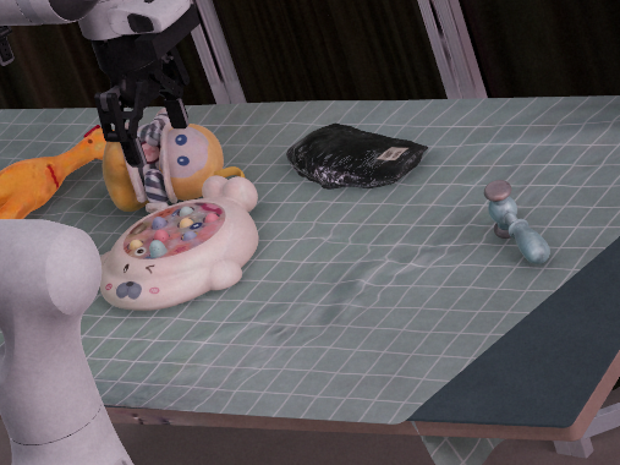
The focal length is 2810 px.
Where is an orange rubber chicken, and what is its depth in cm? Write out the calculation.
Location: (6, 196)
Edge pixels: (25, 159), (51, 197)
Size in the image = sqrt((51 - 25)**2 + (197 - 159)**2) = 46 px
Actual size ~ 6.5 cm
Depth = focal length * actual size / size in the image = 2810 * 6.5 / 46 = 397.1 cm
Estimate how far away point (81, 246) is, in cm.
296.7
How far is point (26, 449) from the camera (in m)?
3.092
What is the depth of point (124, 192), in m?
3.826
